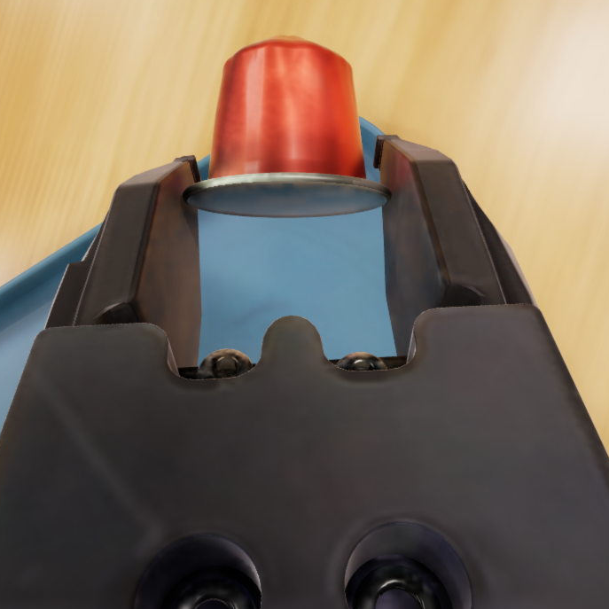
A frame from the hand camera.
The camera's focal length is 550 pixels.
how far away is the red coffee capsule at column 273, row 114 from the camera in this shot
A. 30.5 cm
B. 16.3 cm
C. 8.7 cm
C. 8.7 cm
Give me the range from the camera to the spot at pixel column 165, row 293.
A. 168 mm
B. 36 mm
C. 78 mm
C. 78 mm
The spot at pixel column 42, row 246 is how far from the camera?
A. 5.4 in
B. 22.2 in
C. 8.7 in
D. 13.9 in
C. 8.7 in
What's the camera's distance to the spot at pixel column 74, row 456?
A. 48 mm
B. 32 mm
B. 32 mm
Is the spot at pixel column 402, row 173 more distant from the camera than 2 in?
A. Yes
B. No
A. Yes
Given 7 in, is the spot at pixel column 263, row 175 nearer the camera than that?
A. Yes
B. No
A. Yes
